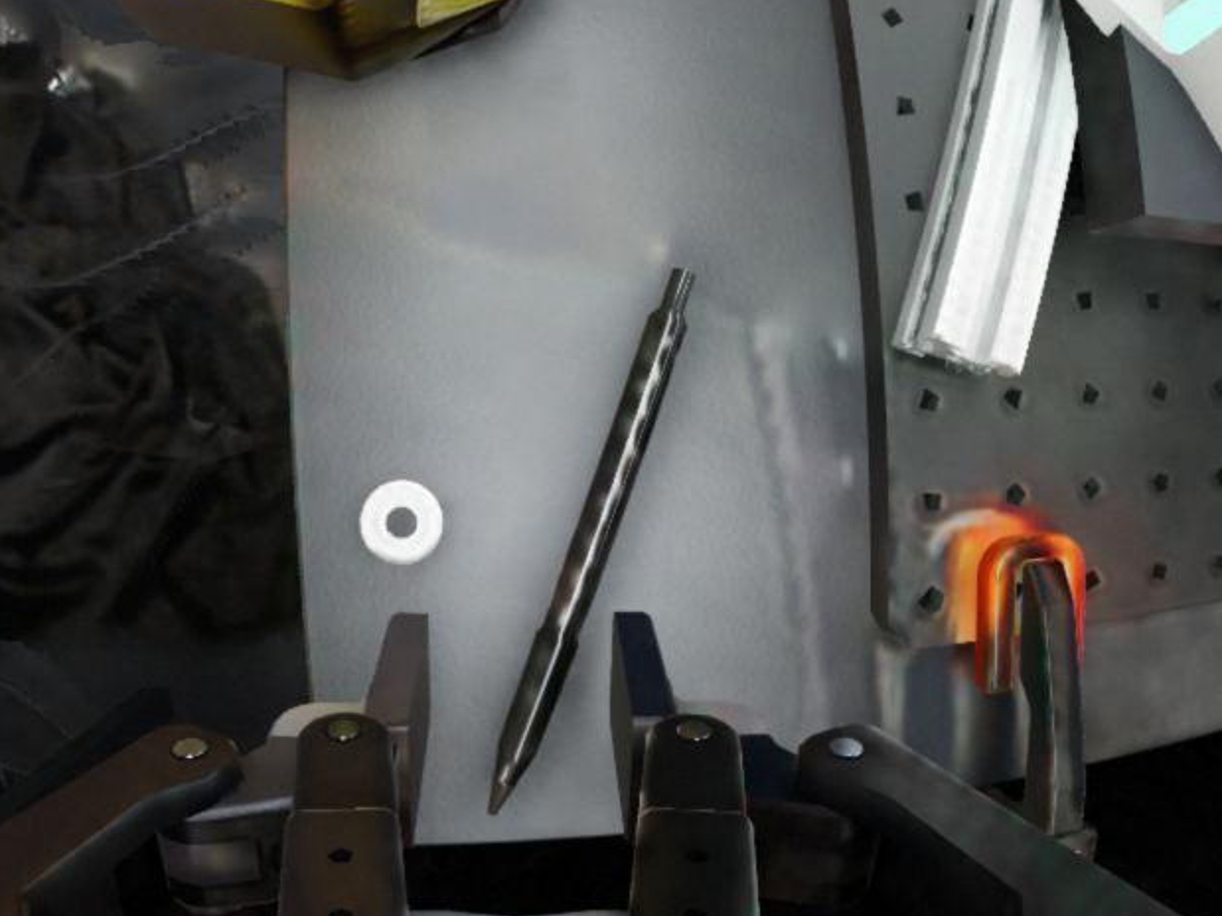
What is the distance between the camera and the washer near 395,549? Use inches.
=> around 9.3 in
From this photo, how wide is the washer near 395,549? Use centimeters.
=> around 2.0 cm
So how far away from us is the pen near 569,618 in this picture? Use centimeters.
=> around 22.9 cm
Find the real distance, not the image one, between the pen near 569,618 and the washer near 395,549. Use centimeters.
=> around 4.6 cm
